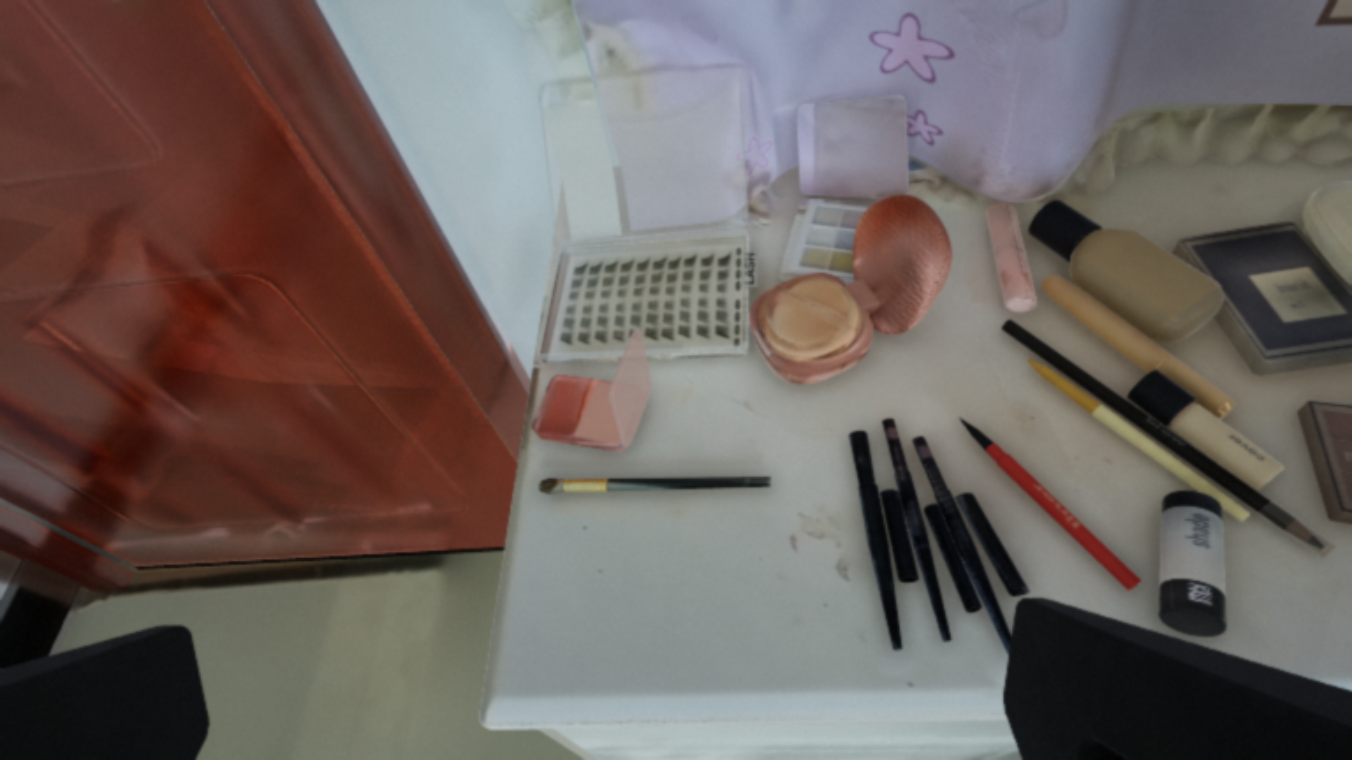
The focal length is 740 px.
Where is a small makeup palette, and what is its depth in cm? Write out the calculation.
Pixel: (875, 129)
Opposite edges: (797, 151), (908, 145)
Apparent span = √((908 - 797)² + (151 - 145)²) = 111 px
Actual span ≈ 7.2 cm
Depth = focal length × actual span / apparent span = 740 × 7.2 / 111 = 48.0 cm
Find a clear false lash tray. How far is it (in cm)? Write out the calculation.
Pixel: (597, 159)
Opposite edges: (553, 220), (747, 212)
Apparent span = √((747 - 553)² + (220 - 212)²) = 194 px
Actual span ≈ 13.8 cm
Depth = focal length × actual span / apparent span = 740 × 13.8 / 194 = 52.6 cm
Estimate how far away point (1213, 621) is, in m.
0.321
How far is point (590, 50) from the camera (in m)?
0.460
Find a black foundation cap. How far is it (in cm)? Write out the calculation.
Pixel: (1051, 226)
Opposite edges: (1038, 211), (1080, 241)
Apparent span = √((1080 - 1038)² + (241 - 211)²) = 52 px
Actual span ≈ 3.2 cm
Depth = focal length × actual span / apparent span = 740 × 3.2 / 52 = 45.5 cm
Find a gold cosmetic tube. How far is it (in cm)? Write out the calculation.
Pixel: (1078, 299)
Opposite edges: (1045, 278), (1159, 364)
Apparent span = √((1159 - 1045)² + (364 - 278)²) = 143 px
Actual span ≈ 7.9 cm
Depth = focal length × actual span / apparent span = 740 × 7.9 / 143 = 40.9 cm
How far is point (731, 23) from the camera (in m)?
0.453
